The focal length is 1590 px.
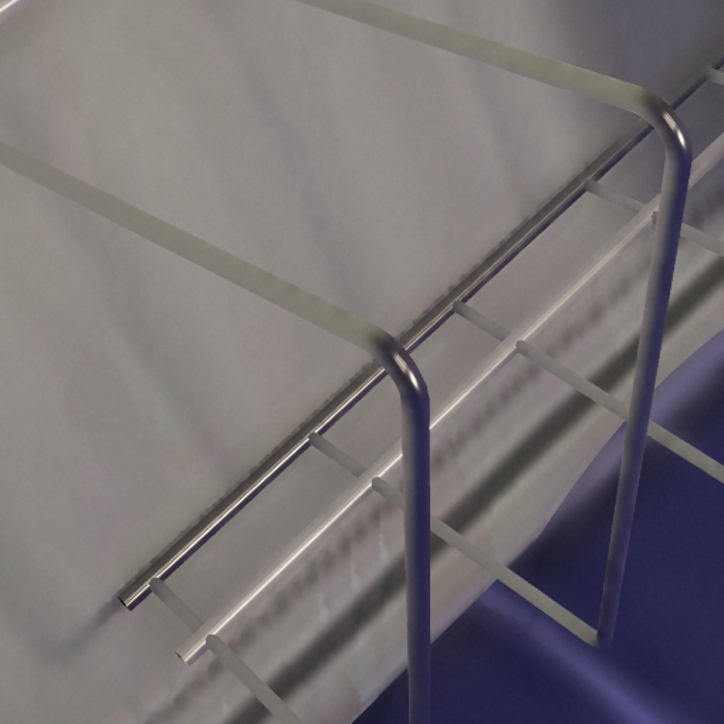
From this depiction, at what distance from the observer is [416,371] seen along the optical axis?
0.422 ft

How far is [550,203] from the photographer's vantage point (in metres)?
0.300

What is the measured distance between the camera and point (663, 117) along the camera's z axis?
0.138m

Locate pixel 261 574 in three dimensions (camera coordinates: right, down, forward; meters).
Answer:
(-0.016, 0.034, 0.263)

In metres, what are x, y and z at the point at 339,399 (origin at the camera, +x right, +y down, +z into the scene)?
(-0.004, 0.007, 0.284)

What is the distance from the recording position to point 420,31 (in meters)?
0.158

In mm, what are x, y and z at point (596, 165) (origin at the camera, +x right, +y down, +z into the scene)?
(45, -38, 303)

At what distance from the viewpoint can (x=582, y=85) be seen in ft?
0.470

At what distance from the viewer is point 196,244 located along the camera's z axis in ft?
0.475

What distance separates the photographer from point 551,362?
0.896ft

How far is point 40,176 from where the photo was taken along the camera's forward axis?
0.533 ft

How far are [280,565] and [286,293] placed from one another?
134 mm

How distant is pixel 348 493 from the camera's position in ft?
0.881
